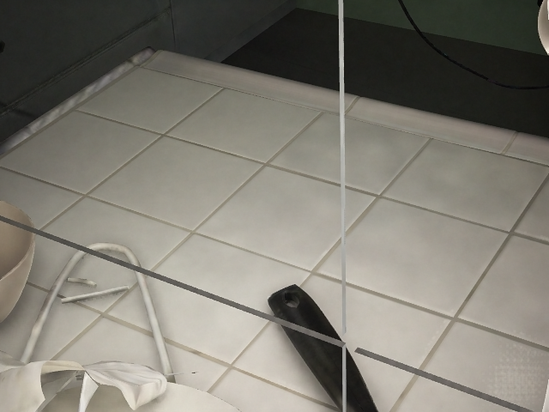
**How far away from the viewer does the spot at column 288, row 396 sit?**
61.7 centimeters

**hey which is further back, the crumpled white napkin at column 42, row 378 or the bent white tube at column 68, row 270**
The bent white tube

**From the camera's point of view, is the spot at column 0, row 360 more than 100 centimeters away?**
No

